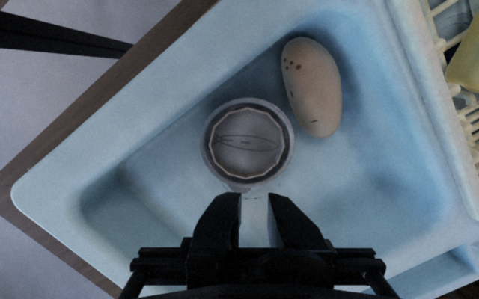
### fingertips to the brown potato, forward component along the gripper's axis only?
1.0 inches

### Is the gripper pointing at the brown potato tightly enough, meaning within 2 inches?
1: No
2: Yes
1

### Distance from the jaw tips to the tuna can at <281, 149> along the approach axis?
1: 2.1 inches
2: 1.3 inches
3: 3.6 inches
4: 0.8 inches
2

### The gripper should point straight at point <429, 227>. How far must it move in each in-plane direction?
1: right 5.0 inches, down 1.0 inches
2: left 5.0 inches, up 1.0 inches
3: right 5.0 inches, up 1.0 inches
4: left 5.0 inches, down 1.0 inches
1

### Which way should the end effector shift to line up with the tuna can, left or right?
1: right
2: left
1

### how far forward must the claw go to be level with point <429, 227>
0.7 inches

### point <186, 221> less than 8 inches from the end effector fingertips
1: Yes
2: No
1

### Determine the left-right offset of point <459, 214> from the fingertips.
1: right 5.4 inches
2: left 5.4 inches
1

